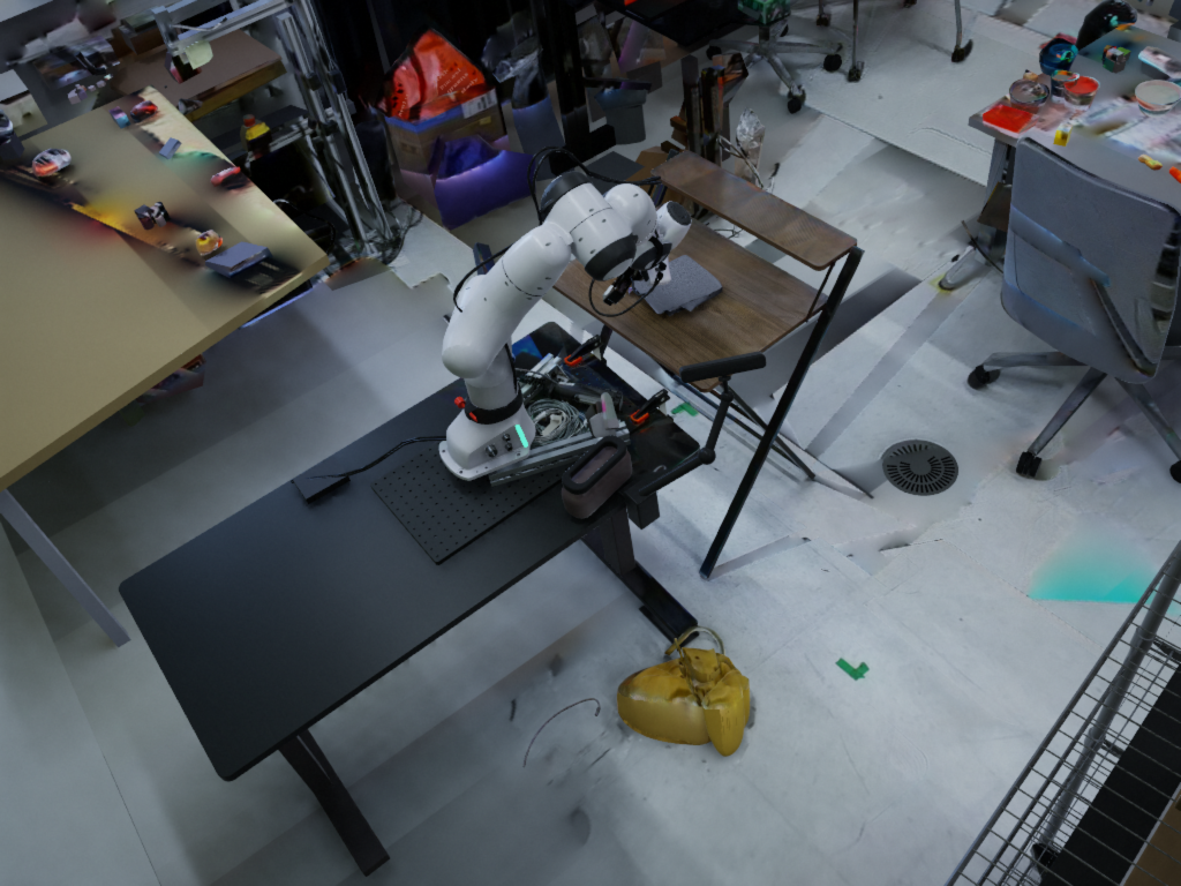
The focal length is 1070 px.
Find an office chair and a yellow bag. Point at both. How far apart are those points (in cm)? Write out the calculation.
Office chair: at (1120, 249), depth ≈ 256.1 cm
Yellow bag: at (694, 689), depth ≈ 268.5 cm
Difference in the image plane ≈ 147.4 cm
Depth difference = 268.5 - 256.1 = 12.4 cm
Total distance = sqrt(difference in the image plane^2 + depth difference^2) = sqrt(147.4^2 + 12.4^2) = 147.9 cm
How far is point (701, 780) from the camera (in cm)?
265.5
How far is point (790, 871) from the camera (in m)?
2.483
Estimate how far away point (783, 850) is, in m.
2.516
